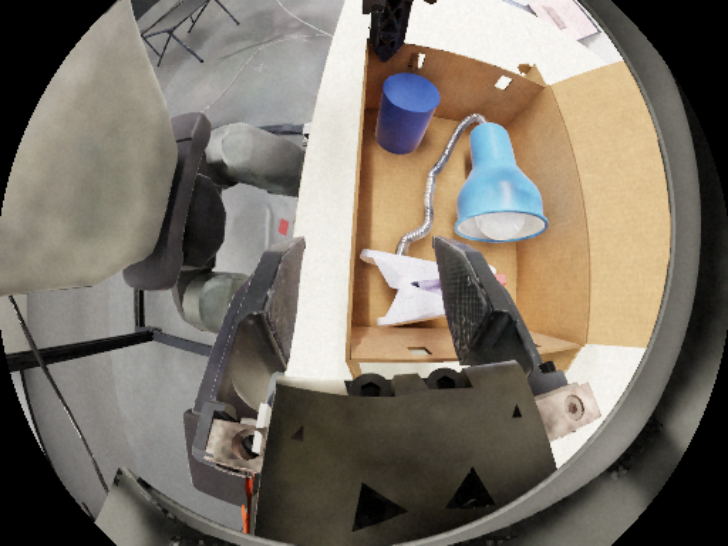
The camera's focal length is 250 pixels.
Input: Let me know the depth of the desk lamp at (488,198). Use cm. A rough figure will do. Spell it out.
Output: Seventeen centimetres
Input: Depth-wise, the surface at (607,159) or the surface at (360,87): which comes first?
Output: The surface at (607,159)
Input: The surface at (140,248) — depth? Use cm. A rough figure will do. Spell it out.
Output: Sixteen centimetres
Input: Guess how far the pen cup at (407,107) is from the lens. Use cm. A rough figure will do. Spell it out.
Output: Seventeen centimetres
